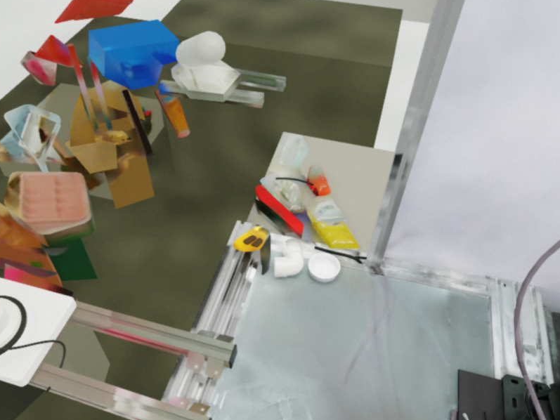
the white pipe elbow at (294,262) range from camera	34.9 in
distance the white pipe elbow at (294,262) to the small white dish at (324,267)	2.6 in
camera range to the small white dish at (324,267)	36.0 in
distance from camera to the surface at (519,350)	24.2 in
estimated 3D distance, the surface at (312,177) to the surface at (519,350)	22.1 in
